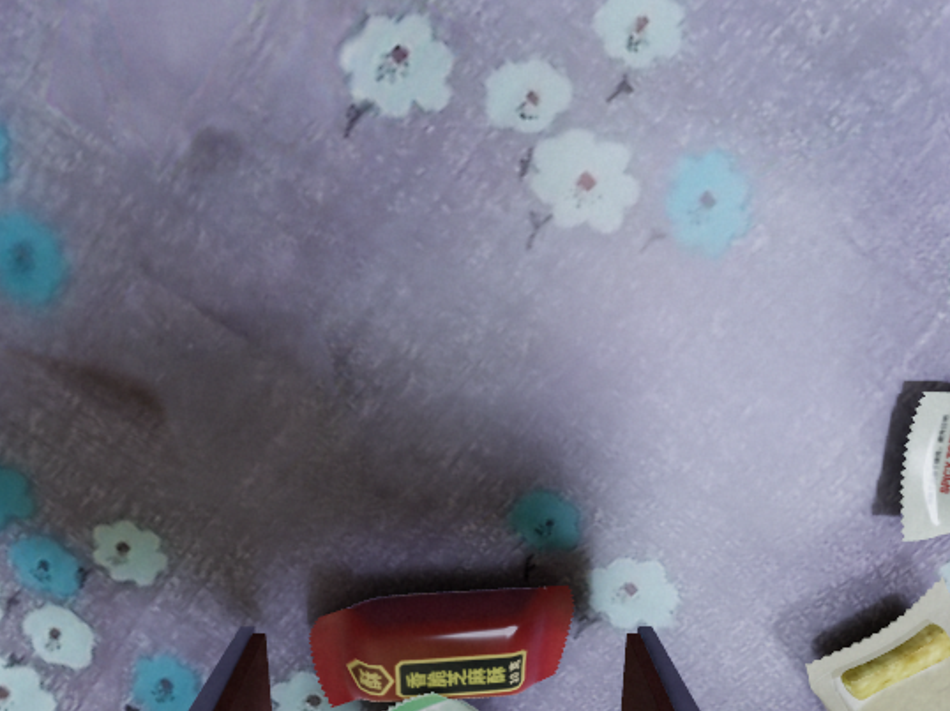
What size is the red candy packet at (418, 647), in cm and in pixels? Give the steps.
Actual size ≈ 7.0 cm
Endpoints: (311, 654), (566, 638)
Size in the image = sqrt((566 - 311)^2 + (654 - 638)^2) = 256 px
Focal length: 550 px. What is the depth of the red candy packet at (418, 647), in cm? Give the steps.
Depth = focal length * actual size / size in the image = 550 * 7.0 / 256 = 15.0 cm
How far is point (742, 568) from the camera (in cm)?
15.5
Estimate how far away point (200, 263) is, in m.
0.14
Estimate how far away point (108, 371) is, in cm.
14.4
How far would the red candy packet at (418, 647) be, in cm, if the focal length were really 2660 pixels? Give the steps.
Depth = focal length * actual size / size in the image = 2660 * 7.0 / 256 = 72.7 cm
